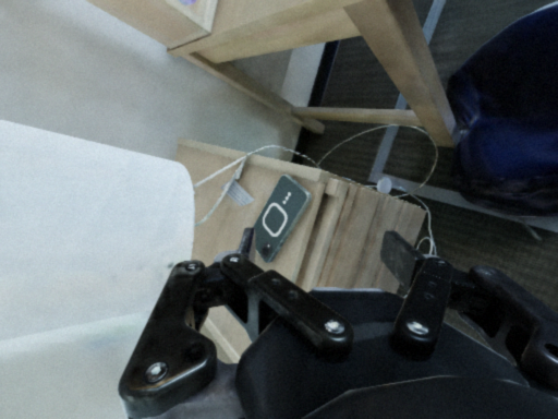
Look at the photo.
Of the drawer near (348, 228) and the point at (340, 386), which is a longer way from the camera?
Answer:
Probably the drawer near (348, 228).
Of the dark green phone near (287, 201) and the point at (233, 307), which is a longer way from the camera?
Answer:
Probably the dark green phone near (287, 201).
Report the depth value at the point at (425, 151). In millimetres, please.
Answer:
I'd say 901 millimetres.
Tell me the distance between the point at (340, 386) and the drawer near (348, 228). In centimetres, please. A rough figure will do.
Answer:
Estimated: 38 centimetres.
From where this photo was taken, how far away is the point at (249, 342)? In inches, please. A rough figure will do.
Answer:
Estimated at 17 inches.
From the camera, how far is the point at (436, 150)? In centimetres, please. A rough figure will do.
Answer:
86 centimetres from the camera.
